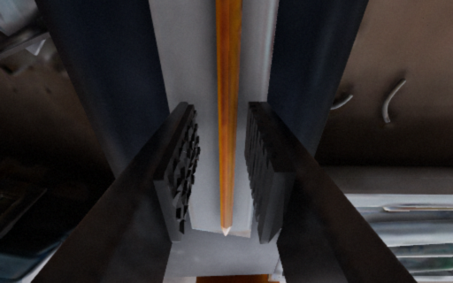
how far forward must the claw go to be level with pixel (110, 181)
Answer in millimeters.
55 millimeters

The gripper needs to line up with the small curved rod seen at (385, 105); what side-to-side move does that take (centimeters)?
11.0 centimeters right

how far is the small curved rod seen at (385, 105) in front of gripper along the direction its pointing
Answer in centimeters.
4.9 centimeters

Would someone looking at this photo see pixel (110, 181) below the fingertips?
yes

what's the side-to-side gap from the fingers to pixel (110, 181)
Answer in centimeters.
10.5 centimeters left

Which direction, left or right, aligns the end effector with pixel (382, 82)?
right

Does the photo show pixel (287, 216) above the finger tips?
no

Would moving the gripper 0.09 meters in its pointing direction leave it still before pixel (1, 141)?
no

